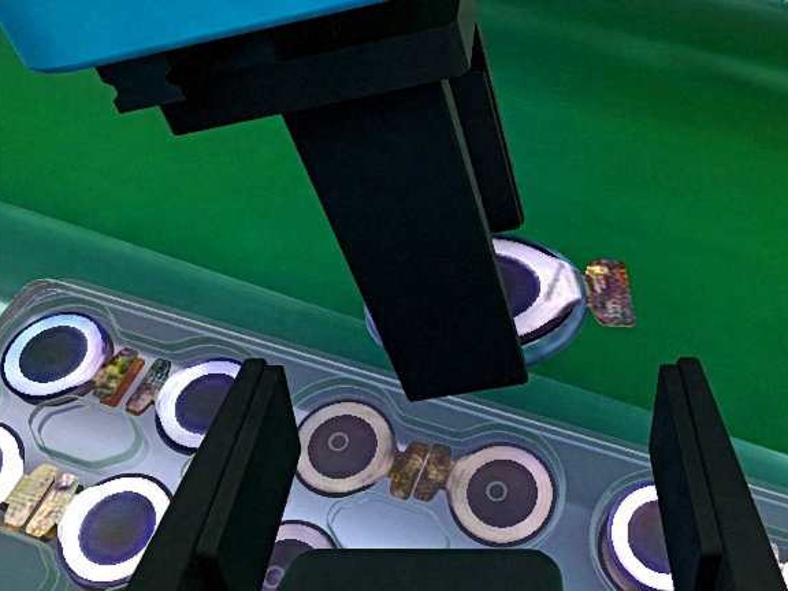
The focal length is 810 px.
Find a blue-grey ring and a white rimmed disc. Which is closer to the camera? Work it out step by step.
Blue-grey ring: at (561, 333), depth ≈ 16.6 cm
White rimmed disc: at (41, 359), depth ≈ 34.7 cm
Comparison: 16.6 < 34.7
Answer: blue-grey ring
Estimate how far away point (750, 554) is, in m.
0.112
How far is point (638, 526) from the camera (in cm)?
30.7
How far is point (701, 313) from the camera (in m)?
0.403
